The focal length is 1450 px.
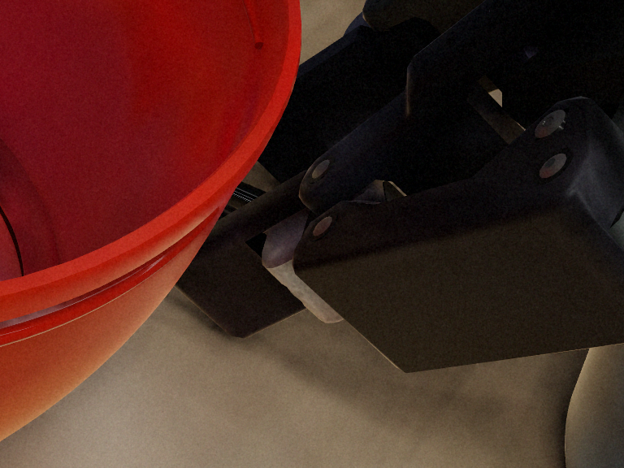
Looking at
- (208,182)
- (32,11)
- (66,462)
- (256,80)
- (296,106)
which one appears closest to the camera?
(208,182)

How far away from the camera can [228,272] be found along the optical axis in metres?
0.258

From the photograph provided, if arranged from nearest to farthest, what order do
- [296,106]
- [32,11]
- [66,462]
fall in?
[66,462] < [32,11] < [296,106]

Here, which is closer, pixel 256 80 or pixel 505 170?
pixel 505 170

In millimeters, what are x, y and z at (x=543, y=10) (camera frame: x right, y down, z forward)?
(34, -33, 212)

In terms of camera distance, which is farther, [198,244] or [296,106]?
[296,106]

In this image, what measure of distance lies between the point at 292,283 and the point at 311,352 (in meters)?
0.043

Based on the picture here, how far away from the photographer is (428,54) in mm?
224

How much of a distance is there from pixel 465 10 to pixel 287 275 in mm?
61

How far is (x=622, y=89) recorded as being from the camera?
199mm

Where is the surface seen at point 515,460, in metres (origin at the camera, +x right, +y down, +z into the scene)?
(0.039, 0.044, 0.279)

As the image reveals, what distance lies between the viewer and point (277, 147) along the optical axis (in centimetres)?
29.5

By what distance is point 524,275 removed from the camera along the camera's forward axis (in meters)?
0.189

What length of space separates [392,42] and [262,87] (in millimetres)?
73

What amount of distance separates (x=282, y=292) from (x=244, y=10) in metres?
0.057

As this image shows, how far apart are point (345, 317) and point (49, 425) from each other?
2.35 inches

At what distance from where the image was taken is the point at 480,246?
18.8 centimetres

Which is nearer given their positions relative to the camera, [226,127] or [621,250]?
[621,250]

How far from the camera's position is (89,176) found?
10.17 inches

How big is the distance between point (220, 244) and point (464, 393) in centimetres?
6.3

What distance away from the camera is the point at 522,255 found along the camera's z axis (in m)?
0.186

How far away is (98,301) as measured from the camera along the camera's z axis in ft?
0.556

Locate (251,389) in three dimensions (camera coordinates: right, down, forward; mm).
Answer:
(-11, 29, 267)
